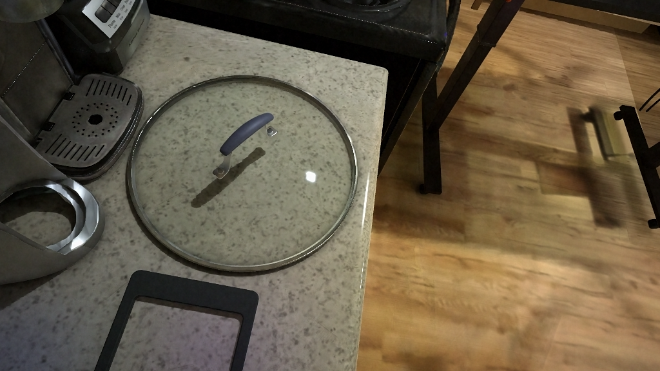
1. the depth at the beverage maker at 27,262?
approx. 42.8 centimetres
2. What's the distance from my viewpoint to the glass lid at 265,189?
approx. 53.4 centimetres
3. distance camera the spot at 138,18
approx. 62.2 centimetres
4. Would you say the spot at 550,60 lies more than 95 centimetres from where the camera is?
yes
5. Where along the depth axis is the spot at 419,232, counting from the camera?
approx. 154.7 centimetres
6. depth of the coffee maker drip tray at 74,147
approx. 52.8 centimetres
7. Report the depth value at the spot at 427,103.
approx. 175.5 centimetres
